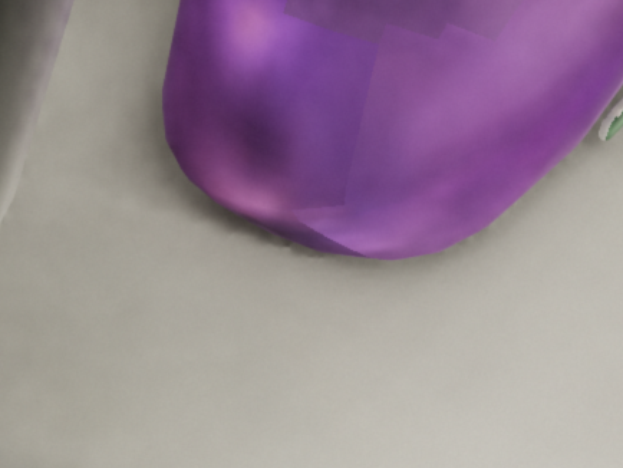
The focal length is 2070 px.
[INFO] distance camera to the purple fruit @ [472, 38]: 27 cm
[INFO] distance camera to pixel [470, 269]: 31 cm
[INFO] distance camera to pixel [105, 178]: 31 cm
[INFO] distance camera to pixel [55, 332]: 30 cm
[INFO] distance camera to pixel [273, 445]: 30 cm
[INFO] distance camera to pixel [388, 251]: 30 cm
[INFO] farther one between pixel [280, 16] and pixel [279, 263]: pixel [279, 263]
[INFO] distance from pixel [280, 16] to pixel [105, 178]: 6 cm
